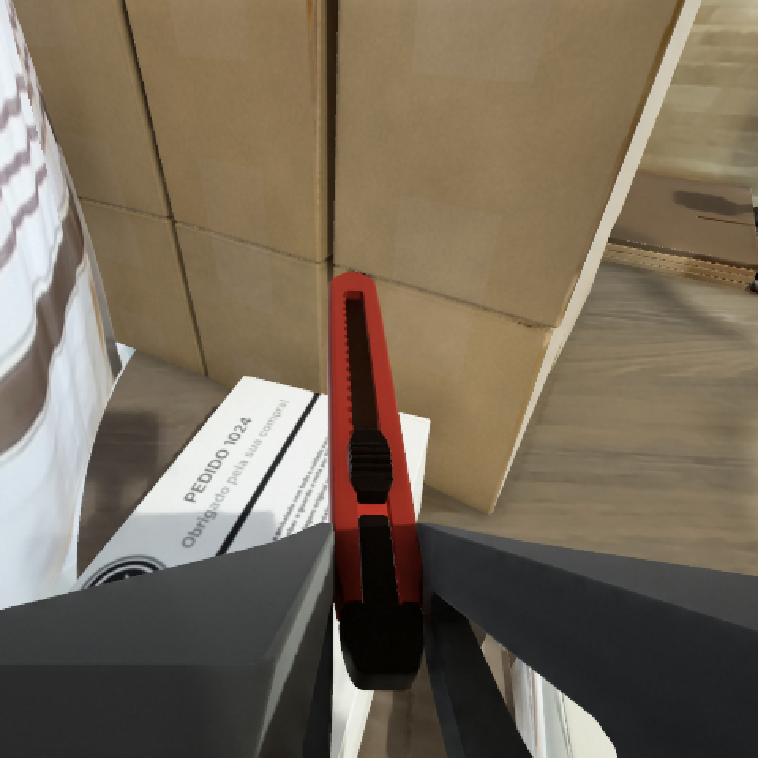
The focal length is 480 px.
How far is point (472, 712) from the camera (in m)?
0.07
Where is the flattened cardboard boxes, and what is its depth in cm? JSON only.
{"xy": [687, 221], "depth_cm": 53.4}
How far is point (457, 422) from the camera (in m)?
0.25
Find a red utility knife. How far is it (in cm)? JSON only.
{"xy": [386, 529], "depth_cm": 8.9}
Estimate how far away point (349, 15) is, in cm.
17.7
